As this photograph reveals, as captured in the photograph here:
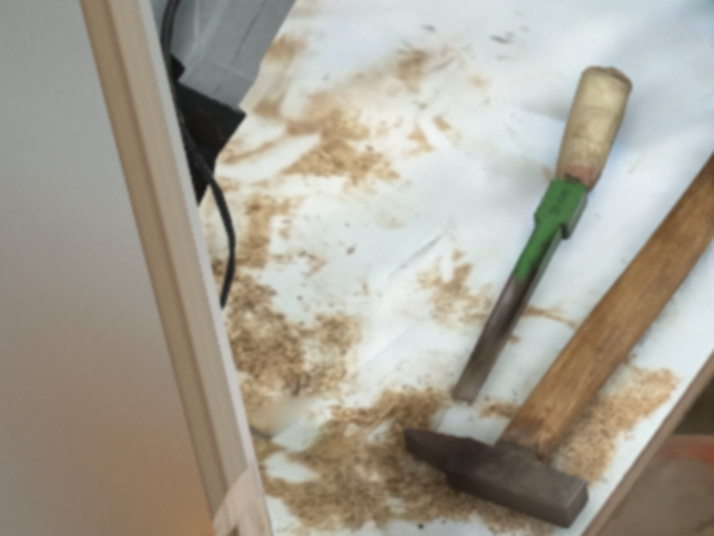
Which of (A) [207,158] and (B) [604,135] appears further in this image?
(B) [604,135]

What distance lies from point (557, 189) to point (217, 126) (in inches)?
11.26

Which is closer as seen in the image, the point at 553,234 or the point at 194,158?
the point at 194,158

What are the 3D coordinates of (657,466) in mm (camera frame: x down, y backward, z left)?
(185, -2924, -280)

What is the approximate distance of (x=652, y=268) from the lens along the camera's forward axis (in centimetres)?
168.8

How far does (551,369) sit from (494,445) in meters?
0.056

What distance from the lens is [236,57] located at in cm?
150.3

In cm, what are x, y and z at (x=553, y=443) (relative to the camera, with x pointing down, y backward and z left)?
(9.1, -163.1, -10.2)

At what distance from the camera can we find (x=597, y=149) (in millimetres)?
1747

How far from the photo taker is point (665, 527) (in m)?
2.942

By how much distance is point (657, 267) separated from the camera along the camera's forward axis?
168.8cm

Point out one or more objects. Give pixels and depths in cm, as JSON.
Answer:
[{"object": "hammer", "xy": [595, 354], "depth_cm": 165.7}, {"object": "chisel", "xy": [559, 223], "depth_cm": 172.5}]

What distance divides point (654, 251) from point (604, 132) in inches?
3.60

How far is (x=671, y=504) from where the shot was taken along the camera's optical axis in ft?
9.633

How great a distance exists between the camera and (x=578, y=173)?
5.708 feet

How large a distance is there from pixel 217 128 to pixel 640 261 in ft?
0.949

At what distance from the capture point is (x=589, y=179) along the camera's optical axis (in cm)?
174.3
